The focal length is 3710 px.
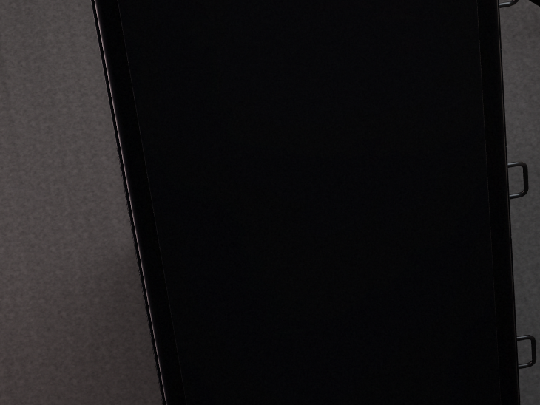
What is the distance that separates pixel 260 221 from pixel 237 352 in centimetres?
25.0

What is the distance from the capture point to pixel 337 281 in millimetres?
4527

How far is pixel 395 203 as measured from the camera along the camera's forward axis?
4.432 m

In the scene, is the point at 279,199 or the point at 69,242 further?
the point at 69,242

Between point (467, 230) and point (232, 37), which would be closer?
point (232, 37)

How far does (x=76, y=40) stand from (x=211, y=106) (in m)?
1.419

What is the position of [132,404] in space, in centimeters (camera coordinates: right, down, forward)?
(-19.2, 28.3, 519.1)

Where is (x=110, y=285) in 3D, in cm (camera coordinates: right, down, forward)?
(-22.9, 12.0, 533.1)

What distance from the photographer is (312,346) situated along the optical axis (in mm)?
4618

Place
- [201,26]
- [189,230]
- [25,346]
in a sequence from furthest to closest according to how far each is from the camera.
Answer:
1. [25,346]
2. [189,230]
3. [201,26]

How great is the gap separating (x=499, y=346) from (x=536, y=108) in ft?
2.829

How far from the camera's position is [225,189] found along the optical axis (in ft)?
14.313

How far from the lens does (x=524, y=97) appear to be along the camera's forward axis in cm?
549.2

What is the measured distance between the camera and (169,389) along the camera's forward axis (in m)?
4.643

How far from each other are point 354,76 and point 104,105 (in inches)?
53.12

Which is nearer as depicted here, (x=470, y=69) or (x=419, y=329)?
(x=470, y=69)

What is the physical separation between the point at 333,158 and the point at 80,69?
4.301 feet

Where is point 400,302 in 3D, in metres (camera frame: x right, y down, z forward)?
(0.161, 0.124, 4.579)

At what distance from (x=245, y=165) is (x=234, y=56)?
0.623ft

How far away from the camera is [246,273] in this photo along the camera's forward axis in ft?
14.724

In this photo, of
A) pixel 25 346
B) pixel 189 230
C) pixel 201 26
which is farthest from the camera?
pixel 25 346

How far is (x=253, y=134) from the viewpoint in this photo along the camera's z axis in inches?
169.11

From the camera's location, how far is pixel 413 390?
4721 mm
